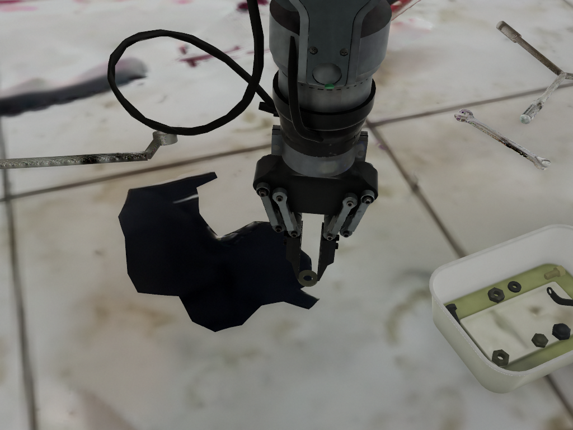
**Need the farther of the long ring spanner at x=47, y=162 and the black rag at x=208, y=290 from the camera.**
long ring spanner

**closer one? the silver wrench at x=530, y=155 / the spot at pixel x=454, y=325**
spot at pixel x=454, y=325

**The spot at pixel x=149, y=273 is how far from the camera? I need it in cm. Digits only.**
69.4

